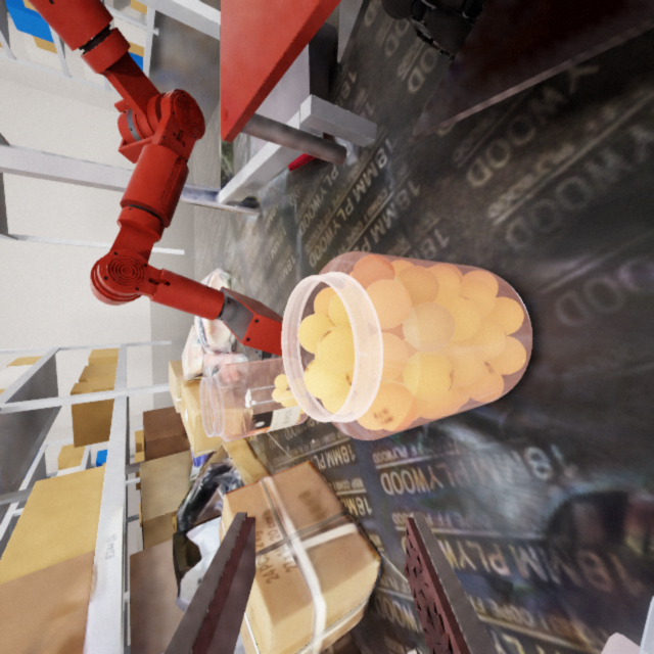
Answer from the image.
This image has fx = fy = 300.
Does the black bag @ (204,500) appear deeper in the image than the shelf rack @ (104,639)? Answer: yes
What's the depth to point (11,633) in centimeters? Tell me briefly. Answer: Approximately 52.0 centimetres.
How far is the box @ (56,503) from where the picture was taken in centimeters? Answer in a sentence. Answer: The box @ (56,503) sits about 83.6 centimetres away.
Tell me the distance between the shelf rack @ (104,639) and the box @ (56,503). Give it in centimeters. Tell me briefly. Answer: Close to 50.2 centimetres.
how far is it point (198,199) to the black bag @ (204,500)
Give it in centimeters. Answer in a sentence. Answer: They're about 87.5 centimetres apart.
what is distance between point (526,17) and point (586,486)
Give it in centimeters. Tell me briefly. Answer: About 36.9 centimetres apart.
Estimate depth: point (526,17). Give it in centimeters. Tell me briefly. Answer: 19.1 centimetres or so.
